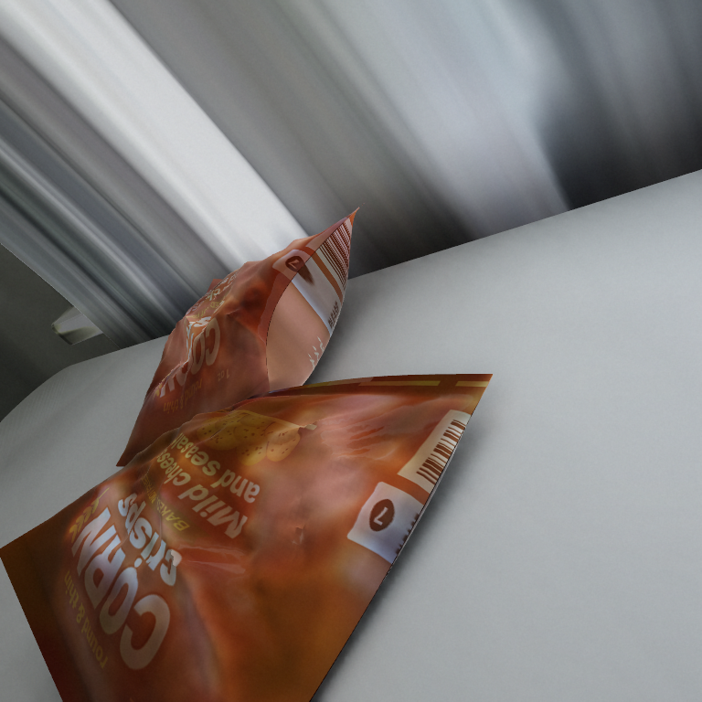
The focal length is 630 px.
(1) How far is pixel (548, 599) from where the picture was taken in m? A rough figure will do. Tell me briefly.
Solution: Pixel (548, 599) appears at a camera distance of 0.14 m.
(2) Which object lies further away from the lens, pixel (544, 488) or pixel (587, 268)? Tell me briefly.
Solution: Comparing pixel (544, 488) with pixel (587, 268), the object at greater depth is pixel (587, 268).
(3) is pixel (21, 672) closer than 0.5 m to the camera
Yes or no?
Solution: Yes.
